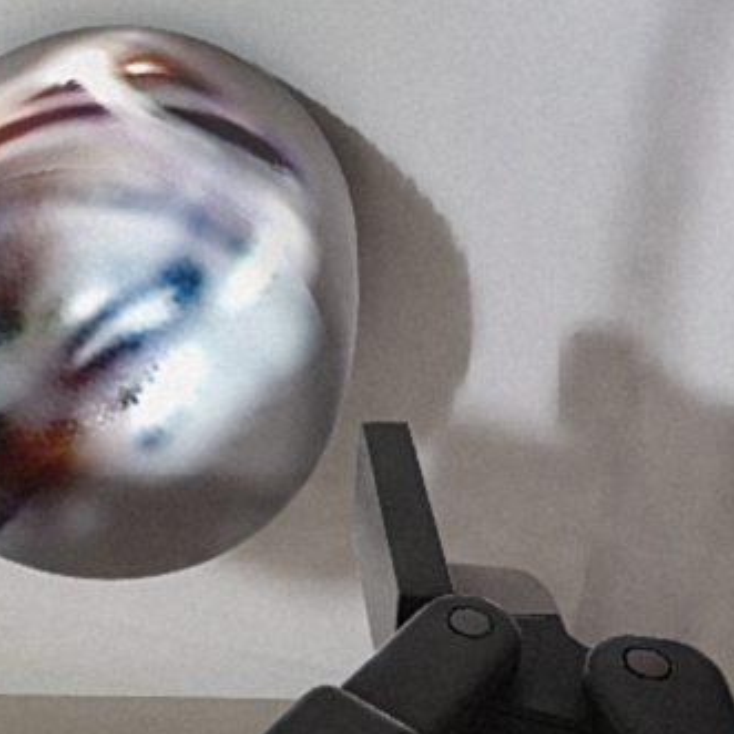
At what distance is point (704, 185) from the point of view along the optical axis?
0.840 ft

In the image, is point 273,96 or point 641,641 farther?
point 273,96

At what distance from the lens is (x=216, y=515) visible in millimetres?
214

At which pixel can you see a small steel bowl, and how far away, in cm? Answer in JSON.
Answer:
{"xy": [103, 260], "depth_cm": 18.9}

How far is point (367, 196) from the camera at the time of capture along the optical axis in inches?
10.04

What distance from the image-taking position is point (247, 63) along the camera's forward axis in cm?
23.7

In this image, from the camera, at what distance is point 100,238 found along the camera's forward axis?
0.188 metres

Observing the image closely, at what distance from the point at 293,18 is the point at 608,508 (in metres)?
0.131

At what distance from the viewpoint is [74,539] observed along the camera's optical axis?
0.214m

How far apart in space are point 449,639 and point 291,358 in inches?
2.79

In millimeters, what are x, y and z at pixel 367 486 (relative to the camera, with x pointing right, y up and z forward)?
(0, -16, 176)

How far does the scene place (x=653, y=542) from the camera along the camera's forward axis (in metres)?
0.292

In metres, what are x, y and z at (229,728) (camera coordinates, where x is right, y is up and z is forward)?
(-0.034, -0.088, 0.309)

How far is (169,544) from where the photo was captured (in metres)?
0.216

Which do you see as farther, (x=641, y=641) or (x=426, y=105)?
(x=426, y=105)

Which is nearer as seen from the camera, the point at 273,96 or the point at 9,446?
the point at 9,446

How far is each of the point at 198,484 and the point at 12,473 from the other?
0.102 feet
